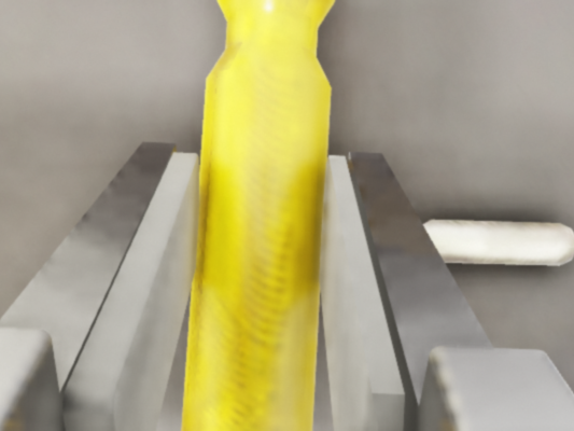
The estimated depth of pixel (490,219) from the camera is 11.0 cm.
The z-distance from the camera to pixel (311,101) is 7.4 cm.
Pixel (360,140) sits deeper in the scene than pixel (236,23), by 3.4 cm.
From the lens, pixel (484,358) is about 3.4 cm away.
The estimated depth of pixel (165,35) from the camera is 11.0 cm.
